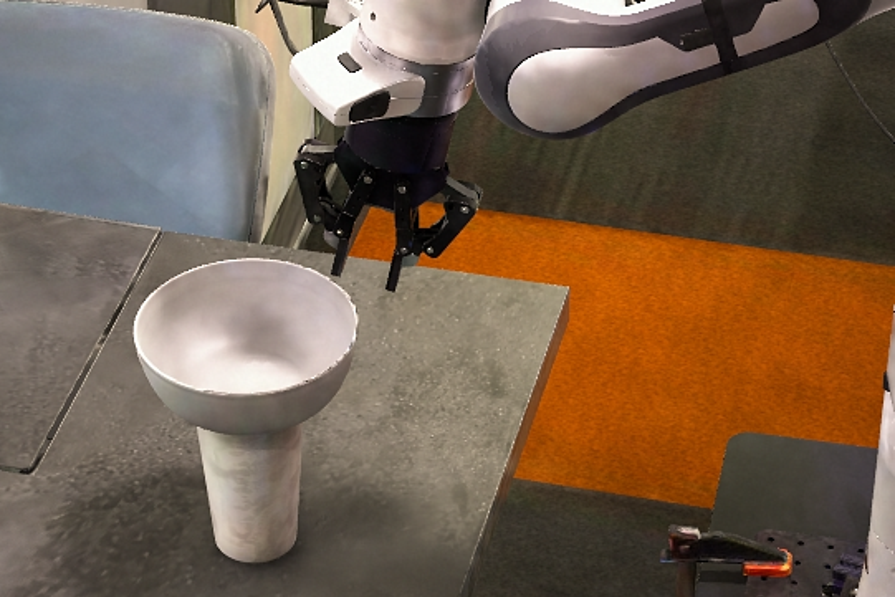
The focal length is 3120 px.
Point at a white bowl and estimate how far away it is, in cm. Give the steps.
Position in the image: (282, 372)
Edge pixels: (136, 347), (355, 347)
Apparent size = 355 − 136 = 219 px
True size ≈ 17.1 cm
Depth = focal length × true size ÷ apparent size = 3120 × 17.1 ÷ 219 = 243.6 cm
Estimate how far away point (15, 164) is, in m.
3.31
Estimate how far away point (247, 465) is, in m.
2.40
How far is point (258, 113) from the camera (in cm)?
322.3
